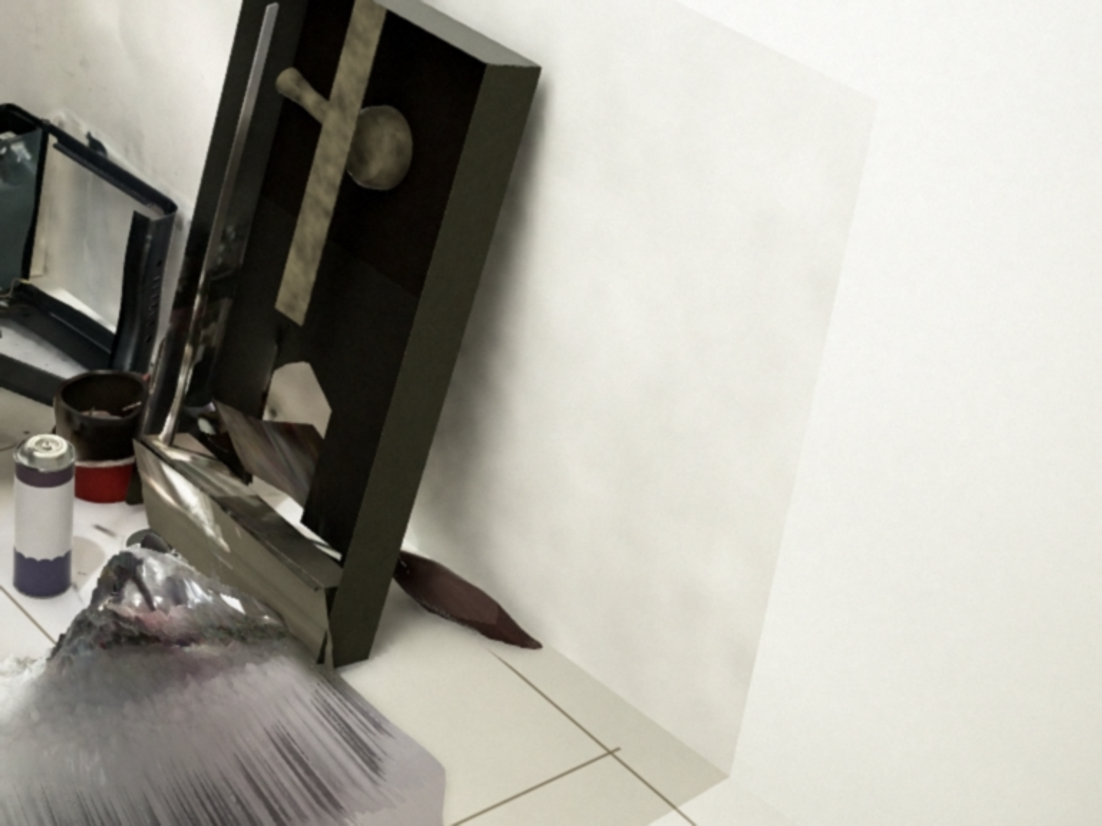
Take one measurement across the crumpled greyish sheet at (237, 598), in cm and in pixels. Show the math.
Physical size ≈ 9.8 cm
Endpoints: (203, 583), (285, 621)
Apparent size = √((285 - 203)² + (621 - 583)²) = 90 px
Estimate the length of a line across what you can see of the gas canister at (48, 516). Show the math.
Physical size ≈ 6.3 cm
Endpoints: (14, 516), (73, 516)
Apparent size = 73 - 14 = 59 px
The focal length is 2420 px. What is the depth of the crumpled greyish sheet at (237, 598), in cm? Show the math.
Distance = focal length · physical size / apparent size = 2420 · 9.8 / 90 = 263.5 cm
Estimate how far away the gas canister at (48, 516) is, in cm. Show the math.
Distance = focal length · physical size / apparent size = 2420 · 6.3 / 59 = 258.4 cm
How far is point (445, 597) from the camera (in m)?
2.738
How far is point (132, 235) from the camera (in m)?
2.968
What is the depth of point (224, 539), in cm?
271.4
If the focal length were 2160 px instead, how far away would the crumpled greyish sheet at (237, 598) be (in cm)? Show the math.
Distance = focal length · physical size / apparent size = 2160 · 9.8 / 90 = 235.2 cm
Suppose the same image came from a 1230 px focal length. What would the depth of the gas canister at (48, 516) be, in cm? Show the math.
Distance = focal length · physical size / apparent size = 1230 · 6.3 / 59 = 131.3 cm
